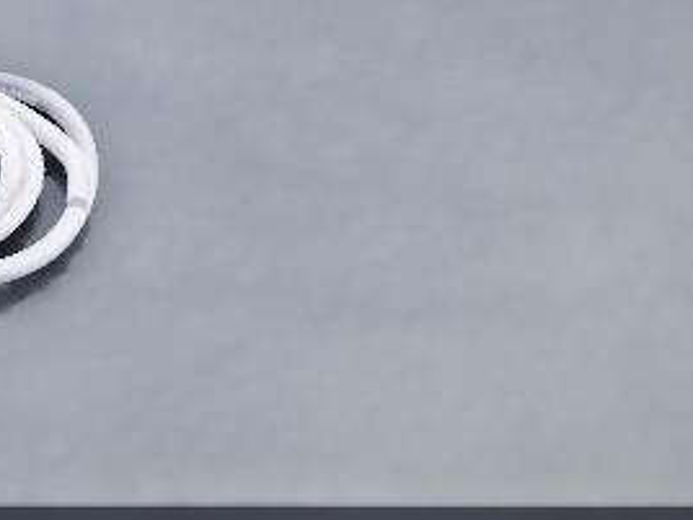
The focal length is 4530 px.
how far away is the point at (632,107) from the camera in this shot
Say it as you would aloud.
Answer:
Eighty-eight centimetres.
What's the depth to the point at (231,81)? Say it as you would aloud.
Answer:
Eighty-seven centimetres.
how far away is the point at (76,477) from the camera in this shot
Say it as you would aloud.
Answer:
Eighty-two centimetres.
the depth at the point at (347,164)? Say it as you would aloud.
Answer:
Eighty-six centimetres.
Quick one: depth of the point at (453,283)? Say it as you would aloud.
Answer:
Eighty-five centimetres.
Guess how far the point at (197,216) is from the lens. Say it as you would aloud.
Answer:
Eighty-six centimetres.
